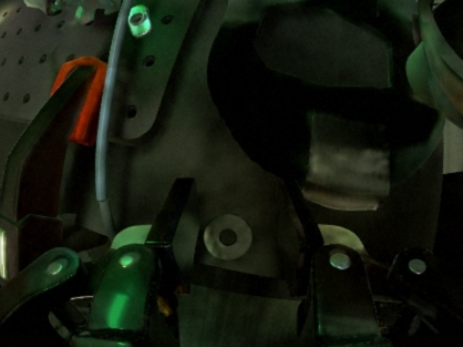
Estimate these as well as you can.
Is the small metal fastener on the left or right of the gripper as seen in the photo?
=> Left
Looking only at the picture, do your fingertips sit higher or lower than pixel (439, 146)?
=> Lower
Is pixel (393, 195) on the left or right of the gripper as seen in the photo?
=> Right
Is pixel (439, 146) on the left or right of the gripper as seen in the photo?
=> Right
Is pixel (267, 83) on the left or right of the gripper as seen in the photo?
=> Right
